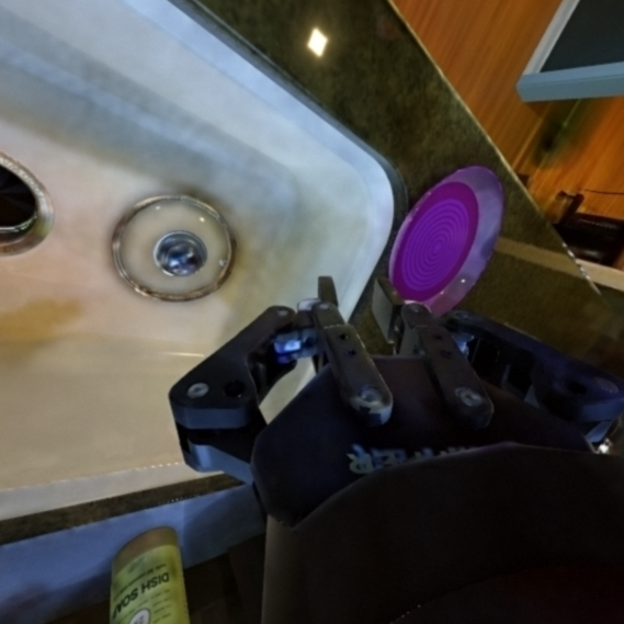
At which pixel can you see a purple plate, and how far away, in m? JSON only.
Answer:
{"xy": [457, 257], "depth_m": 0.377}

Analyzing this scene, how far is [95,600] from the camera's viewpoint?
339mm

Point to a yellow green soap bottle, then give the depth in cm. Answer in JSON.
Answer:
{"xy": [139, 569], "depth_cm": 29.6}

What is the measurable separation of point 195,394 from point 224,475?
0.356 metres

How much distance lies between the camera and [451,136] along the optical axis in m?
0.275

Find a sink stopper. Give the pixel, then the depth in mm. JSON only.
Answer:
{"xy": [171, 263], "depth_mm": 361}

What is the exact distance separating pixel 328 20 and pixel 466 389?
0.236 meters

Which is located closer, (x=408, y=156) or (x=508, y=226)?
(x=408, y=156)

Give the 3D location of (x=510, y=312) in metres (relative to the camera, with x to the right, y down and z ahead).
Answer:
(0.394, -0.006, 0.567)

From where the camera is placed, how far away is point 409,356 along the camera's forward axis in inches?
3.98

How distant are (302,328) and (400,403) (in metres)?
0.052

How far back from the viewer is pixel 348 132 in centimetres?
22.6

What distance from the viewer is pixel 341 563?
0.127 ft

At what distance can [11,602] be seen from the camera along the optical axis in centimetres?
28.0

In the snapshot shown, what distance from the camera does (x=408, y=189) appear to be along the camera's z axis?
0.918 feet

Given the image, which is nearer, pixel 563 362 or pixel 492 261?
pixel 563 362

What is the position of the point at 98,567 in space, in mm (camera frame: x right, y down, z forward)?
(-220, 259, 316)

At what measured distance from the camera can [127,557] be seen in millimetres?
306

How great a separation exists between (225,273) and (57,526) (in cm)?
31.6

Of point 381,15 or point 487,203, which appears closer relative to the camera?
point 381,15
